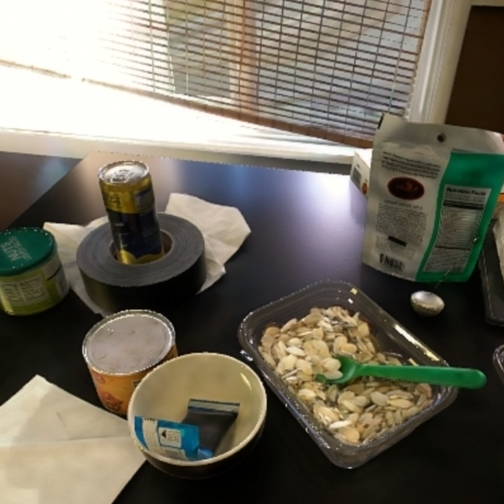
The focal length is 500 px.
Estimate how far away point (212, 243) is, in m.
0.694
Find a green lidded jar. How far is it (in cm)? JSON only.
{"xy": [29, 286], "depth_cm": 56.4}
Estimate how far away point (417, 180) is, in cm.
55.1
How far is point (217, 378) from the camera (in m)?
0.465
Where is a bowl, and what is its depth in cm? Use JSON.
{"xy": [207, 372], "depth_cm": 46.4}
